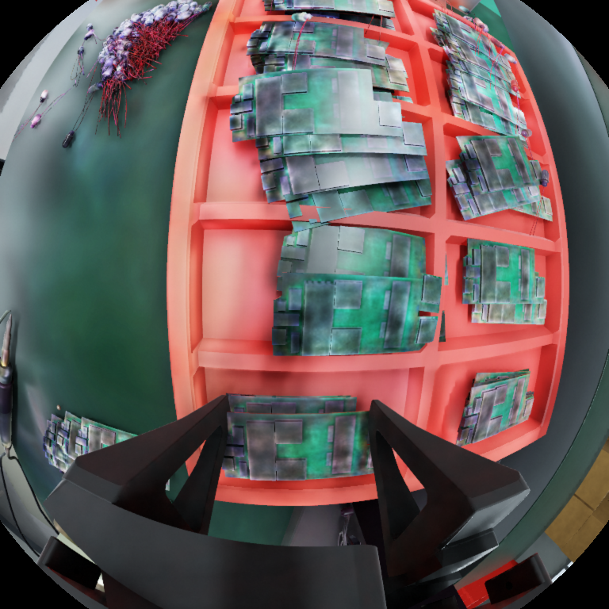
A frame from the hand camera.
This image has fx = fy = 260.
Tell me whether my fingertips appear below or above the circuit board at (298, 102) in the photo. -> below
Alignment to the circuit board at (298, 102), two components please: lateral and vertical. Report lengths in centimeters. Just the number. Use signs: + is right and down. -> [-0.1, -14.2]
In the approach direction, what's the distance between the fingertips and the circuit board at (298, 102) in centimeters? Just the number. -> 3.4
